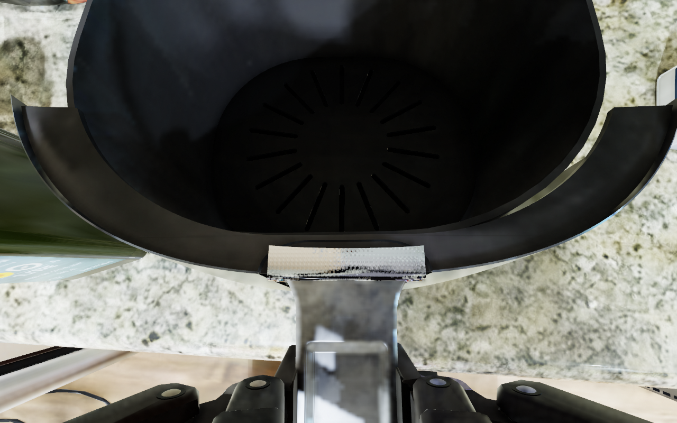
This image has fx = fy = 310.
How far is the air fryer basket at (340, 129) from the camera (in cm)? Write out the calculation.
Real span ≈ 20.3 cm
Edges: (213, 146), (473, 142)
Span in the image = √((473 - 213)² + (146 - 142)²) = 260 px
Depth = focal length · real span / span in the image = 310 · 20.3 / 260 = 24.2 cm
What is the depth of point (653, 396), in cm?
108.8
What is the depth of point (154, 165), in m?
0.16
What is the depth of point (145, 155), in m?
0.16
